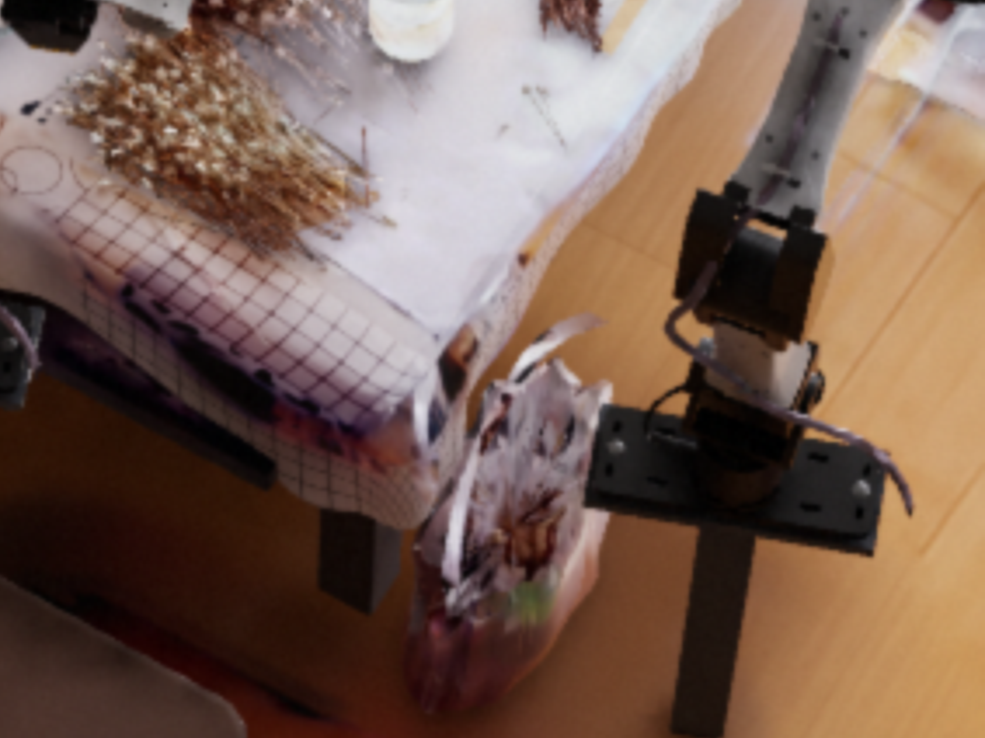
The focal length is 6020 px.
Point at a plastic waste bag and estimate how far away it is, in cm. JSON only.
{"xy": [489, 621], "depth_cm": 454.4}
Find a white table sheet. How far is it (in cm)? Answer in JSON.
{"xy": [495, 50], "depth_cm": 449.4}
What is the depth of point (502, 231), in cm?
443.3
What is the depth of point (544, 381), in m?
4.598
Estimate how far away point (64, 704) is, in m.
4.423
